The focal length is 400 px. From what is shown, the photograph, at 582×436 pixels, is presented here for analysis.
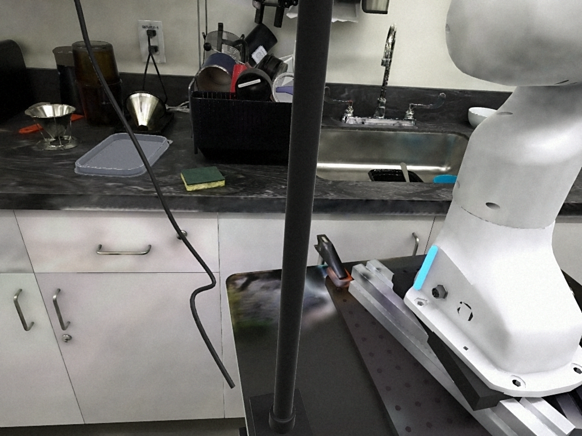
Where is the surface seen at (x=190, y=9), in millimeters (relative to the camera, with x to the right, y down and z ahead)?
(-296, -611, 1167)

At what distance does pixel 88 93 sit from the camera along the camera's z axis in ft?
3.431

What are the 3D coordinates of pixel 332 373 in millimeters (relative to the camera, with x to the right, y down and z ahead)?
(52, 197, 502)

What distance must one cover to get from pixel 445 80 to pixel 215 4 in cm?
78.2

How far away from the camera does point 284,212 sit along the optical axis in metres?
0.835

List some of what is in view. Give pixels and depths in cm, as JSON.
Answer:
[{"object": "dish rack", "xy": [262, 131], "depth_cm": 88.0}, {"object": "metal coffee filter", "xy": [138, 107], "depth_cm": 106.2}]

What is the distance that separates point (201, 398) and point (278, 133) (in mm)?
791

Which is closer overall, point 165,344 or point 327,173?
point 165,344

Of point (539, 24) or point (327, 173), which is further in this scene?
point (327, 173)

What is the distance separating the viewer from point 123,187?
0.809m

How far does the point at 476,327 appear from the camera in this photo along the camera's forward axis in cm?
44.3

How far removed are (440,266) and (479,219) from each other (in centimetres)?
7.8

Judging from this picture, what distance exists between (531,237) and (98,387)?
1.114 metres

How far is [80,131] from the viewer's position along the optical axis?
1.060 m

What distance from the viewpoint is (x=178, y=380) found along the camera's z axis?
3.592 feet

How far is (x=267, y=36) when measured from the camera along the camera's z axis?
3.766 ft

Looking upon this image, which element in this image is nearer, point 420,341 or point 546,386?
point 546,386

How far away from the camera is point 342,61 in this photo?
1.279 m
